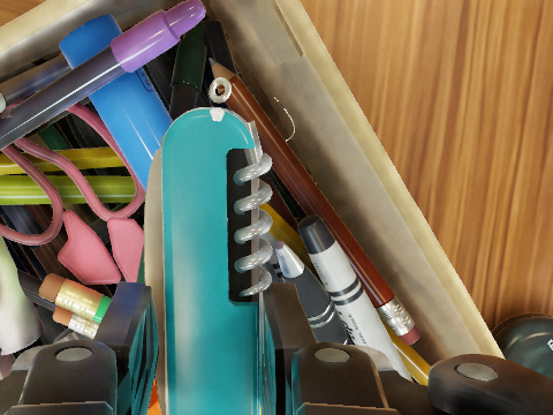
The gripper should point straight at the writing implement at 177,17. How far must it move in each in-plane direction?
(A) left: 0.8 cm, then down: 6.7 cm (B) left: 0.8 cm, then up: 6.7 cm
B
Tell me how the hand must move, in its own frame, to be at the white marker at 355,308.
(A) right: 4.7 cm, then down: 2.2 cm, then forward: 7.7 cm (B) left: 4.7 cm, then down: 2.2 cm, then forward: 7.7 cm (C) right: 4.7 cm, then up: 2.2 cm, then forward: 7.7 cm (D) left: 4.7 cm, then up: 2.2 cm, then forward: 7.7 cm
A
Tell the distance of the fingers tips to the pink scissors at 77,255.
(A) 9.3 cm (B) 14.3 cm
A
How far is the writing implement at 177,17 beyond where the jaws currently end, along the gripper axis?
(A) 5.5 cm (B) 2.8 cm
A
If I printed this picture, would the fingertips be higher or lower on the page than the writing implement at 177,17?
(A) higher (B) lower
B
